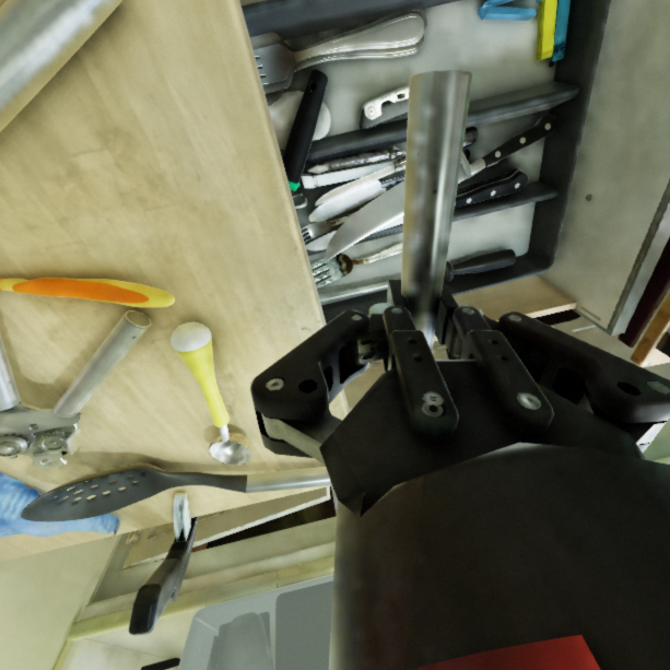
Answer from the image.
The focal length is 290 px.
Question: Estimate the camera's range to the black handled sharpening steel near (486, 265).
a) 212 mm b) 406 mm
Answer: b

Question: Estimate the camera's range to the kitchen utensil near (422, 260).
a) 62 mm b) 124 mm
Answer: b

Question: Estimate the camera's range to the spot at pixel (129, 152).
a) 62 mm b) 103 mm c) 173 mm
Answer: c

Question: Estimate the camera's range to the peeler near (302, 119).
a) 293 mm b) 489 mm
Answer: a

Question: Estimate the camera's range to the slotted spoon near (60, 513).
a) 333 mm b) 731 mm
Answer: a

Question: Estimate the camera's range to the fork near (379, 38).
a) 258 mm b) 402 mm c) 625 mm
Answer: a

